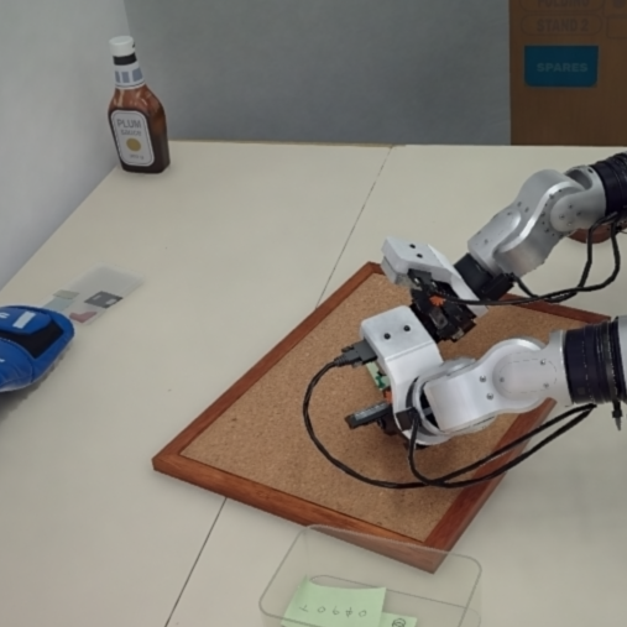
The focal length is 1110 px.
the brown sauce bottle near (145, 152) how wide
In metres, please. 0.08 m
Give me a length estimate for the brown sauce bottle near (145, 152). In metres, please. 0.17 m
